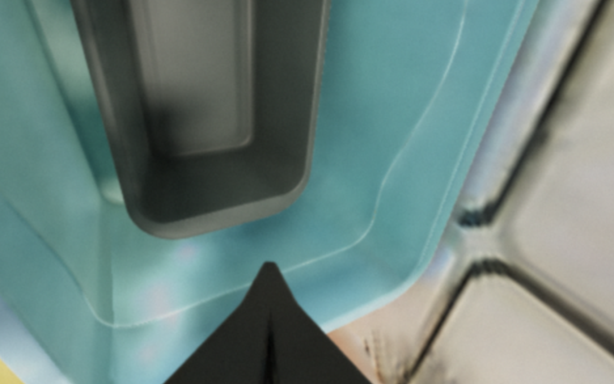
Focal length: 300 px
Tell me which of point <217, 160> and point <254, 324> sits nearer to the lens. Tell me briefly. Answer: Between point <217, 160> and point <254, 324>, the one more in the foreground is point <254, 324>.
Tell me which of point <162, 169> and point <214, 309> sits nearer to the lens. Tell me briefly. Answer: Between point <162, 169> and point <214, 309>, the one more in the foreground is point <214, 309>.
Tell me which of point <299, 0> and point <89, 303> sits nearer to the lens. Tell me briefly. Answer: Between point <299, 0> and point <89, 303>, the one more in the foreground is point <89, 303>.
What's the distance to point <304, 109> from the camera position? (Unit: inches) Tell me briefly. Answer: The range from the camera to point <304, 109> is 8.1 in.
Any idea how far point <254, 324> is from point <217, 160>? (Unit: inches) Tell me briefly. Answer: Taking depth into account, point <254, 324> and point <217, 160> are 7.3 in apart.
